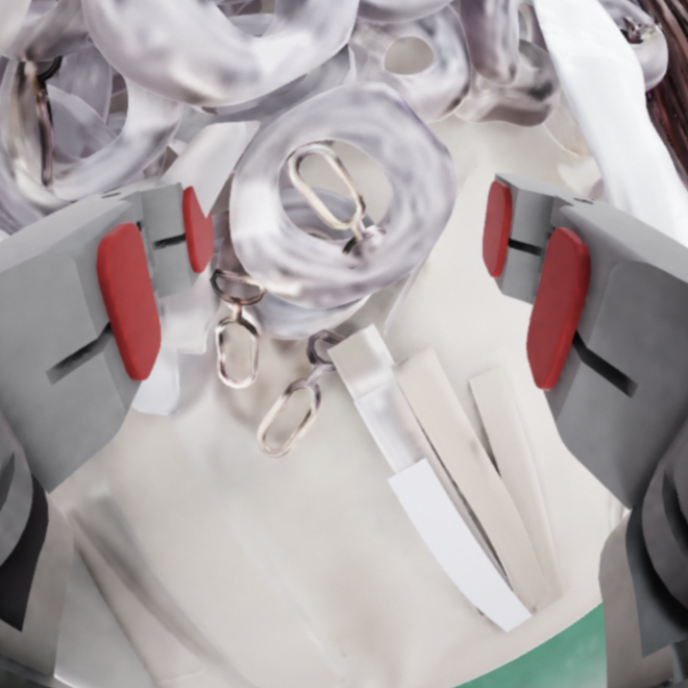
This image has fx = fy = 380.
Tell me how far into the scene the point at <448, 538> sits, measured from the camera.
That's 18.6 centimetres.
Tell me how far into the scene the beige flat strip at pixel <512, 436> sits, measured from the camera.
That's 21.0 centimetres.
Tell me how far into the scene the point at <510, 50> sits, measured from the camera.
That's 15.0 centimetres.
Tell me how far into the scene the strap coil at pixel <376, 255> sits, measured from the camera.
That's 15.5 centimetres.
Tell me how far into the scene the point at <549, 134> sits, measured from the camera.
That's 21.5 centimetres.
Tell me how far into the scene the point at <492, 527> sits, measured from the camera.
That's 19.1 centimetres.
